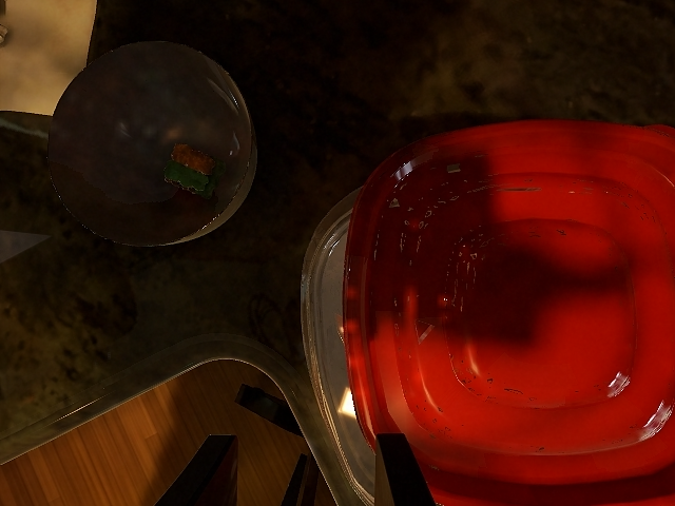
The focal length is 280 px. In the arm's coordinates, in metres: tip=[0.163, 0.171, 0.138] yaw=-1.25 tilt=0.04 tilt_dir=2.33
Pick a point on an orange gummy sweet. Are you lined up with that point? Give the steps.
Orange gummy sweet: pixel (207, 163)
Going straight down, the gripper lands at: (326, 375)
Offset right in the picture ≈ -0.091 m
Offset up in the picture ≈ 0.123 m
Picture right, in the arm's axes = (cos(yaw), sin(yaw)) = (cos(-1.25), sin(-1.25)) = (0.315, -0.949)
Picture up, in the arm's axes = (-sin(yaw), cos(yaw)) = (0.949, 0.315)
Move = offset right × picture right + offset up × picture up = -0.091 × (0.315, -0.949) + 0.123 × (0.949, 0.315) = (0.088, 0.125) m
New position = tip + move = (0.163, 0.171) + (0.088, 0.125) = (0.251, 0.296) m
Length of the move = √(0.088² + 0.125²) = 0.153 m
Lined up (within 0.02 m)? 0.153 ≥ 0.02, so no
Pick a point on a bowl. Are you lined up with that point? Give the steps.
Bowl: pixel (160, 99)
Going straight down, the gripper lands at: (326, 375)
Offset right in the picture ≈ -0.123 m
Offset up in the picture ≈ 0.168 m
Picture right, in the arm's axes = (cos(yaw), sin(yaw)) = (cos(-1.25), sin(-1.25)) = (0.315, -0.949)
Picture up, in the arm's axes = (-sin(yaw), cos(yaw)) = (0.949, 0.315)
Move = offset right × picture right + offset up × picture up = -0.123 × (0.315, -0.949) + 0.168 × (0.949, 0.315) = (0.121, 0.170) m
New position = tip + move = (0.163, 0.171) + (0.121, 0.170) = (0.284, 0.341) m
Length of the move = √(0.121² + 0.170²) = 0.209 m
Lined up (within 0.02 m)? 0.209 ≥ 0.02, so no
